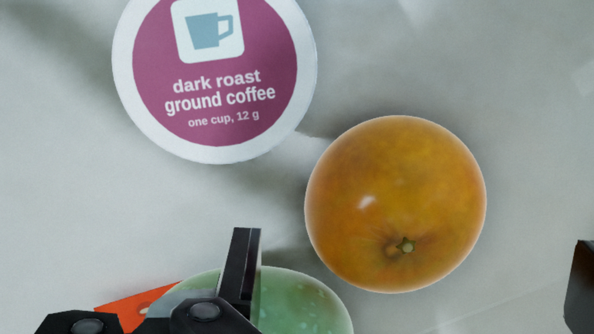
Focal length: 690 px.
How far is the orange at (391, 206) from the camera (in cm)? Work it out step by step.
Real size: about 5.2 cm
Endpoints: (329, 269), (460, 139)
Apparent size = sqrt((460 - 329)^2 + (269 - 139)^2) = 185 px
Distance from the camera = focal length * real size / apparent size = 690 * 5.2 / 185 = 19.4 cm
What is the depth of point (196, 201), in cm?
22.7
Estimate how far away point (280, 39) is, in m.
0.166
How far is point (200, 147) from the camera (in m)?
0.174
